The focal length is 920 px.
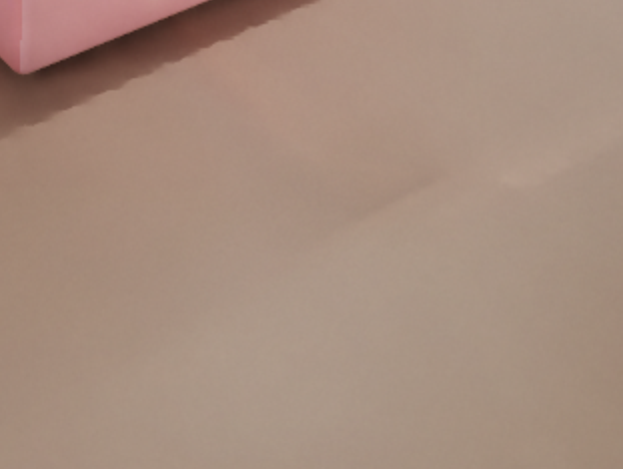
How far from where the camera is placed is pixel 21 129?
0.37 meters

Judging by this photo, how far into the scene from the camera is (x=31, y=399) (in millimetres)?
295

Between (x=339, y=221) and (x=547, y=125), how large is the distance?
0.433ft

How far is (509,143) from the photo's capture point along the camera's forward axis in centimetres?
44.4

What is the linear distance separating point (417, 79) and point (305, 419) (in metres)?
0.20

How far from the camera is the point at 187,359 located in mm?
322

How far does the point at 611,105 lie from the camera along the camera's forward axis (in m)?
0.48

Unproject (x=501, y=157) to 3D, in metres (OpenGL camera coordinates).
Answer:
(0.083, 0.035, -0.436)

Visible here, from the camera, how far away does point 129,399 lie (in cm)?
30.5

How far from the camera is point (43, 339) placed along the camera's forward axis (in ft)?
1.02

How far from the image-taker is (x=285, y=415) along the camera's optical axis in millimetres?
318

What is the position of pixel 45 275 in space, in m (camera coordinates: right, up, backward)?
(-0.097, -0.015, -0.328)

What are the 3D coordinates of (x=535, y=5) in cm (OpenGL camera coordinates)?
(11.9, 12.5, -52.9)

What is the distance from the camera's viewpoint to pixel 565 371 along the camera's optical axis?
0.36 metres
